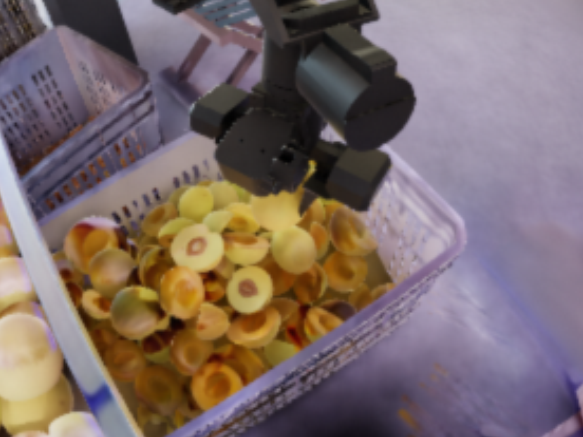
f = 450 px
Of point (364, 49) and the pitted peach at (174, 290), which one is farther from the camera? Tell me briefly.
It would be the pitted peach at (174, 290).
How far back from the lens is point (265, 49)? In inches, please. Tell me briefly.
12.8 inches.
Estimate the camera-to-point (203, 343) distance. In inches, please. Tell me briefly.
The camera is 20.8 inches from point (203, 343).
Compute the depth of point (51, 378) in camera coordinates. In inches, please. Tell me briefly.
Roughly 11.1 inches from the viewpoint.
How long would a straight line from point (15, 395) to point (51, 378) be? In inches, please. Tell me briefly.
I get 1.2 inches.
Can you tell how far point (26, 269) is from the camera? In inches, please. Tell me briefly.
Around 12.8 inches.
